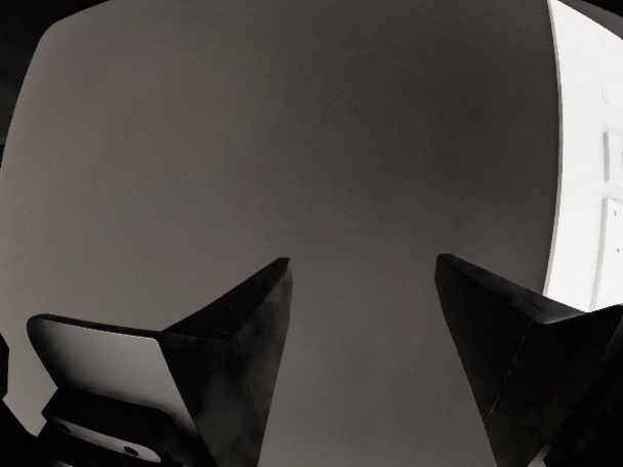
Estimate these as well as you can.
<question>Would you say the surface at x=417, y=12 is less than 50cm from the gripper's fingertips? Return a boolean.</question>
<answer>true</answer>
<question>Please give the three-axis offset from the jaws to the surface at x=274, y=419.</question>
<answer>Move the gripper 4.9cm left, 14.0cm down and 3.6cm forward.</answer>
<question>Where's the surface at x=444, y=202 relative to the claw, left or right?</question>
<answer>The surface at x=444, y=202? right.</answer>
<question>Is the gripper going to be short of the surface at x=444, y=202 even after moving 5cm in the direction it points? Return a boolean.</question>
<answer>true</answer>
